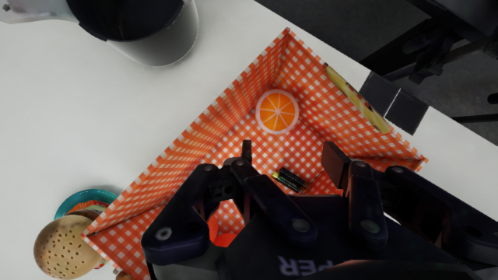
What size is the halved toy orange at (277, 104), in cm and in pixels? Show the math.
True span ≈ 5.4 cm
Opposite edges: (277, 88), (277, 134)
Apparent span = 134 - 88 = 46 px
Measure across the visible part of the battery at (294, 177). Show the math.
True span ≈ 4.5 cm
Opposite edges: (279, 169), (308, 186)
Apparent span = sqrt((308 - 279)^2 + (186 - 169)^2) = 34 px
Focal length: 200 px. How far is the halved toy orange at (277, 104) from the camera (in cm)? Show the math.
Depth = focal length * true span / apparent span = 200 * 5.4 / 46 = 23.5 cm
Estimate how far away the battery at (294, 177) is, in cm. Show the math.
Depth = focal length * true span / apparent span = 200 * 4.5 / 34 = 26.5 cm
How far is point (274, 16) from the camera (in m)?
0.284
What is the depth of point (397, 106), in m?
0.294
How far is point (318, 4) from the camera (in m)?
1.079
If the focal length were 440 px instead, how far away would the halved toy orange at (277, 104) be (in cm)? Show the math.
Depth = focal length * true span / apparent span = 440 * 5.4 / 46 = 51.7 cm
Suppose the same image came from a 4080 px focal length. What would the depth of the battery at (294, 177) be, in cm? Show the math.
Depth = focal length * true span / apparent span = 4080 * 4.5 / 34 = 540.0 cm
